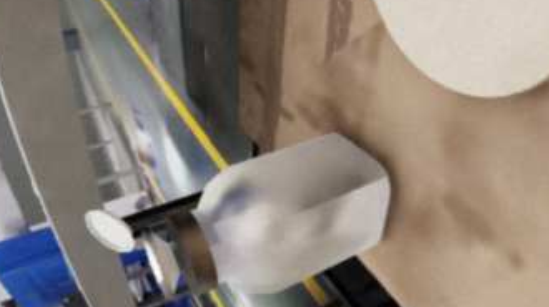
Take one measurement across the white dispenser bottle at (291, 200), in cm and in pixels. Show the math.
Real span ≈ 6.5 cm
Edge pixels: (273, 152), (319, 272)
Span in the image = √((319 − 273)² + (272 − 152)²) = 129 px
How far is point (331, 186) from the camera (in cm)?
19.4
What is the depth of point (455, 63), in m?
0.139
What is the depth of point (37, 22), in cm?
18.5
